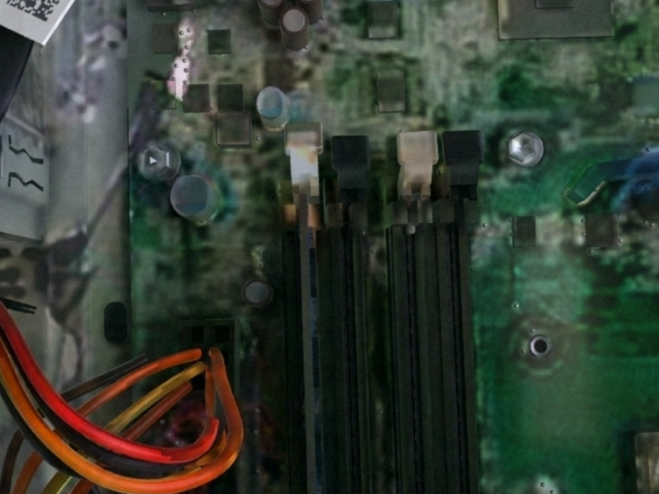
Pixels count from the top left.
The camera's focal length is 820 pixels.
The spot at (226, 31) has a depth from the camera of 17 centimeters.
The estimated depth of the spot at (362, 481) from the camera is 15 centimeters.
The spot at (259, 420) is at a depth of 16 centimeters.
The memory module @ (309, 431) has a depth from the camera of 13 centimeters.
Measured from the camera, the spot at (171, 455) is 10 centimeters away.
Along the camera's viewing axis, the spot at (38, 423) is 9 centimeters out.
